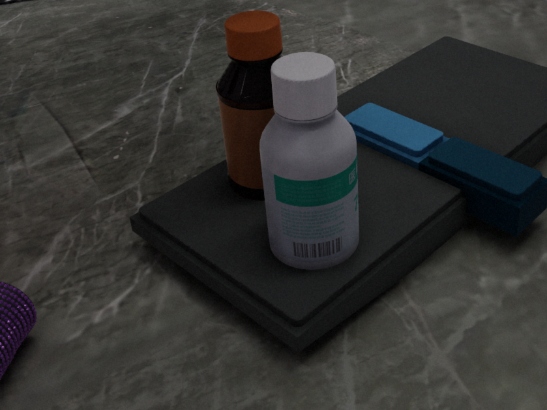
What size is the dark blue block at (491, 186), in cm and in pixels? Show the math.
Actual size ≈ 6.8 cm
Edges: (427, 156), (542, 211)
Size in pixels = √((542 - 427)² + (211 - 156)²) = 127 px
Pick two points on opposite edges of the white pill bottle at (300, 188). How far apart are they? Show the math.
Actual size ≈ 4.3 cm
Edges: (264, 191), (357, 184)
Size in pixels = √((357 - 264)² + (191 - 184)²) = 93 px
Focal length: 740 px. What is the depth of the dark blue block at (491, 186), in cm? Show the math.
Distance from the camera = focal length × actual size / size in pixels = 740 × 6.8 / 127 = 39.6 cm
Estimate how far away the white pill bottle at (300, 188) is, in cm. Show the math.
Distance from the camera = focal length × actual size / size in pixels = 740 × 4.3 / 93 = 34.2 cm
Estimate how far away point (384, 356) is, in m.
0.333
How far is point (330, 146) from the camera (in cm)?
32.0
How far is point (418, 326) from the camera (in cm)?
34.8
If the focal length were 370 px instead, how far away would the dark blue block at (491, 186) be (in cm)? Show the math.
Distance from the camera = focal length × actual size / size in pixels = 370 × 6.8 / 127 = 19.8 cm
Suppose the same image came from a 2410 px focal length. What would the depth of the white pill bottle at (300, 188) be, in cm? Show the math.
Distance from the camera = focal length × actual size / size in pixels = 2410 × 4.3 / 93 = 111.4 cm
